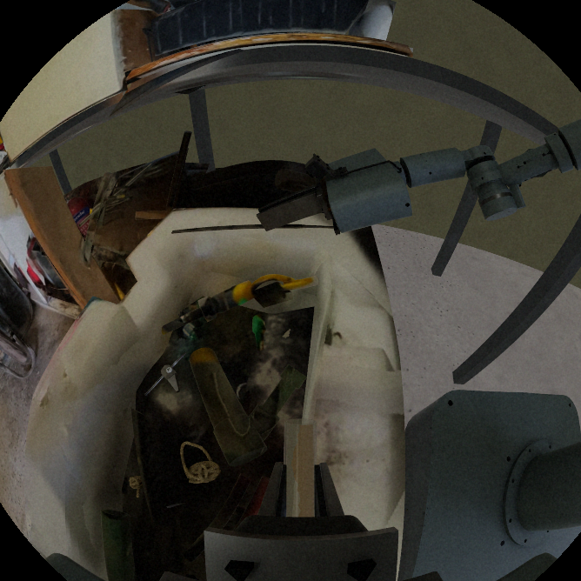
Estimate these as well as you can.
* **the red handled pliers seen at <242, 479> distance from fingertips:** 11.7 cm
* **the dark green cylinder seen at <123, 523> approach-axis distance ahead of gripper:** 3.8 cm
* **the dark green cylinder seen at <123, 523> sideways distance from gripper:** left: 19.0 cm
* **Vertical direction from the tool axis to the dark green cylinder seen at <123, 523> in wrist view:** down
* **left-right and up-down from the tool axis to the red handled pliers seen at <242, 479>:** left: 5.7 cm / down: 5.5 cm
